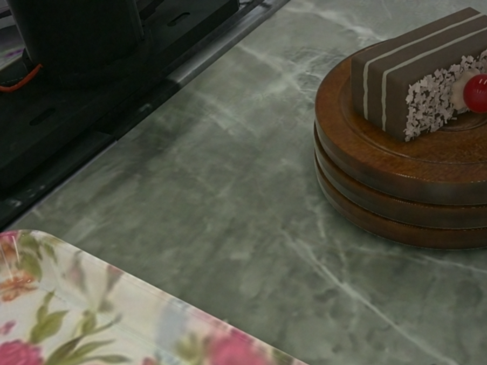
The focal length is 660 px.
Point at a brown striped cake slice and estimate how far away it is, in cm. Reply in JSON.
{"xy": [403, 82], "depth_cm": 24.0}
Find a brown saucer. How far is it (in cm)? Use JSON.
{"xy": [381, 225], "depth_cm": 25.7}
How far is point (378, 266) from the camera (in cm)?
25.2
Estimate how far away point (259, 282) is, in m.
0.253
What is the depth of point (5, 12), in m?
0.425
